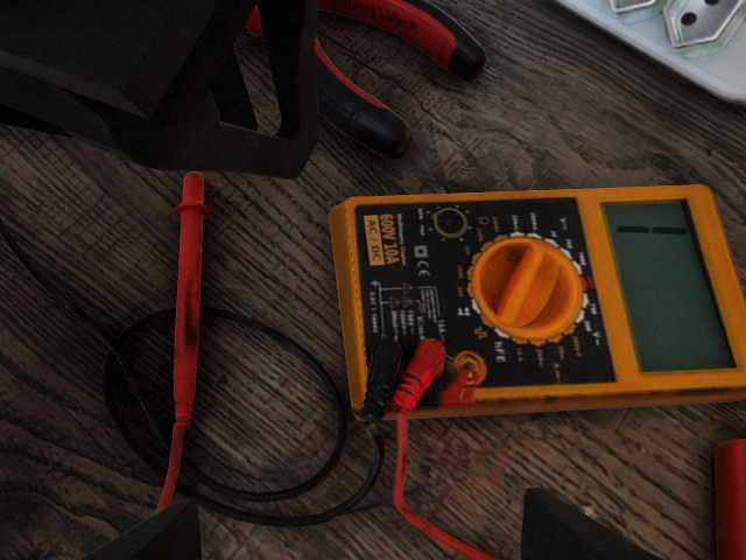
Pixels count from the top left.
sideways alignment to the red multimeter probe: left by 57 millimeters
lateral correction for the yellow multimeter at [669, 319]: right
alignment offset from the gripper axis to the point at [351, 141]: left by 6 millimeters, up by 45 millimeters
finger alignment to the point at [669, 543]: right by 92 millimeters, down by 63 millimeters
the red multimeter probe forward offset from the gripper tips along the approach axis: 106 millimeters
